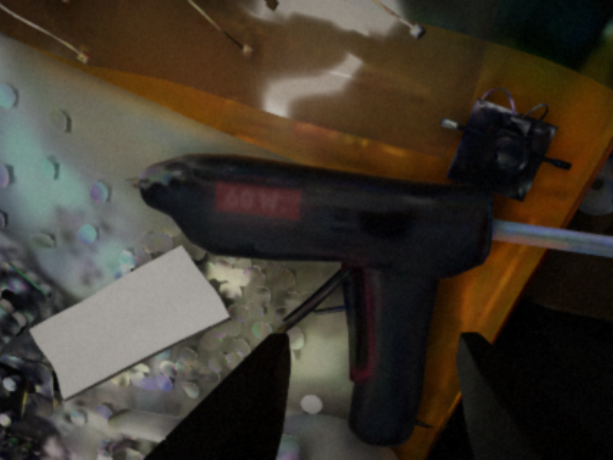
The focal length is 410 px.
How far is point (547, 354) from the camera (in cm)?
37.5
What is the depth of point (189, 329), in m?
0.253
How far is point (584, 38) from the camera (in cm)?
19.2
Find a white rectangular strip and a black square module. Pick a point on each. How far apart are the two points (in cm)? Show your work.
White rectangular strip: pixel (170, 302), depth: about 24.9 cm
Black square module: pixel (507, 137), depth: about 18.9 cm
Difference across the image: about 20.3 cm
Depth difference = 24.9 - 18.9 = 6.0 cm
Distance = sqrt(difference across the image^2 + depth difference^2) = sqrt(20.3^2 + 6.0^2) = 21.2 cm
